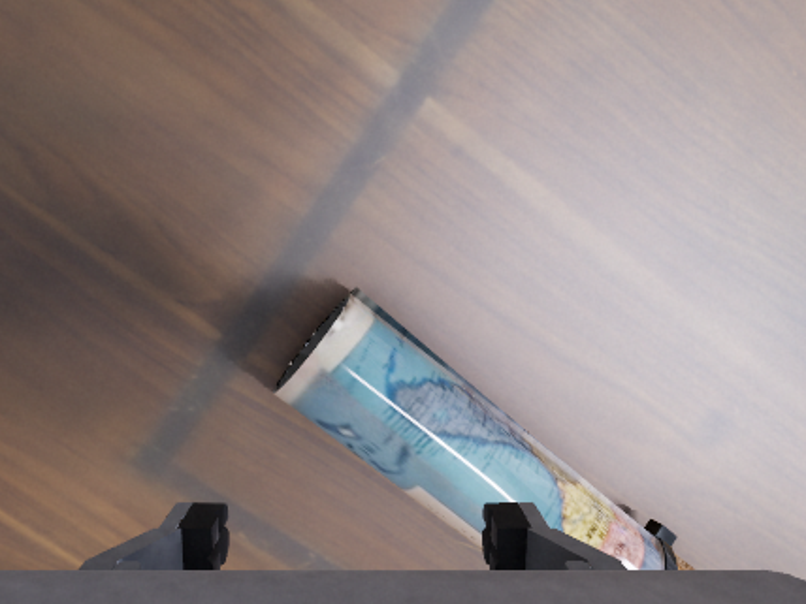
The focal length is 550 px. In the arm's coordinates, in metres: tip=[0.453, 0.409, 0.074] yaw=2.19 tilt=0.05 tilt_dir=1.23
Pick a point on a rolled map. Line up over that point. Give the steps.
Rolled map: pixel (351, 399)
Where the gripper would land: (353, 409)
Gap right in the picture ≈ -0.002 m
Gap up in the picture ≈ 0.005 m
Picture right, in the arm's axes = (cos(yaw), sin(yaw)) = (cos(2.19), sin(2.19)) = (-0.580, 0.814)
Picture up, in the arm's axes = (-sin(yaw), cos(yaw)) = (-0.814, -0.580)
Move = gap right * picture right + gap up * picture up = -0.002 * (-0.580, 0.814) + 0.005 * (-0.814, -0.580) = (-0.003, -0.005) m
Target = tip + move = (0.453, 0.409) + (-0.003, -0.005) = (0.450, 0.404) m
Length of the move = sqrt((-0.003)^2 + (-0.005)^2) = 0.006 m
Lined up before the move (within 0.02 m)? 0.006 < 0.02, so yes
